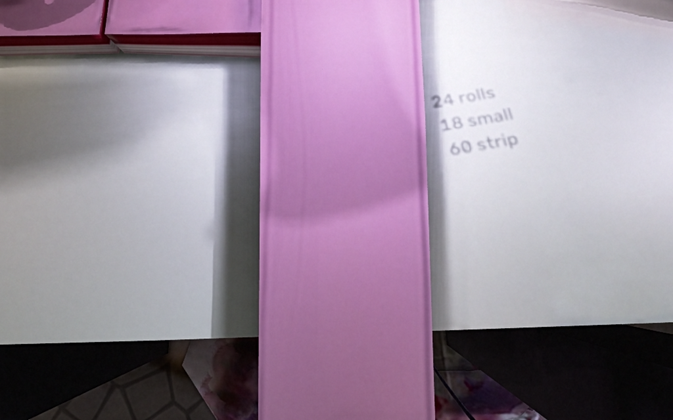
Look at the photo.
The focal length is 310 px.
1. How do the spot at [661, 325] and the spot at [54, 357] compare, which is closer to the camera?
The spot at [54, 357].
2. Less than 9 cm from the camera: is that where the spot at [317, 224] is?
No.
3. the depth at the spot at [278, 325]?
11.4 cm.
